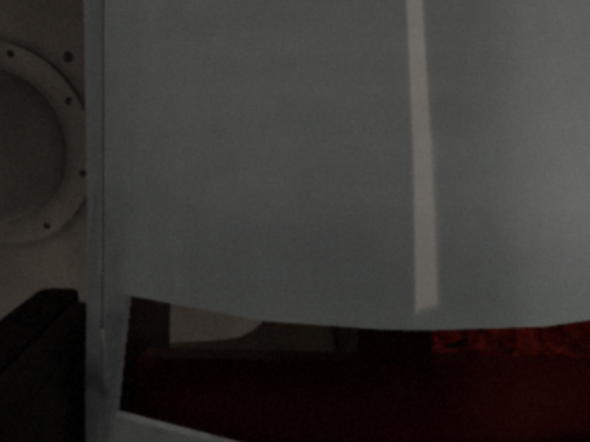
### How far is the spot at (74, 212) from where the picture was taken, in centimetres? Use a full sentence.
Seen from the camera, the spot at (74, 212) lies at a depth of 94.2cm.

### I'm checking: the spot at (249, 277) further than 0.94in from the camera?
yes

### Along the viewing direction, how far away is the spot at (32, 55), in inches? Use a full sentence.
The camera is separated from the spot at (32, 55) by 35.6in.

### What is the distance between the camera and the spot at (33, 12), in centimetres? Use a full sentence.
The distance between the lens and the spot at (33, 12) is 90.3cm.

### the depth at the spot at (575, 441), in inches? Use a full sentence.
The distance between the lens and the spot at (575, 441) is 2.3in.

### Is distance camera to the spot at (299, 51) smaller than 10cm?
yes

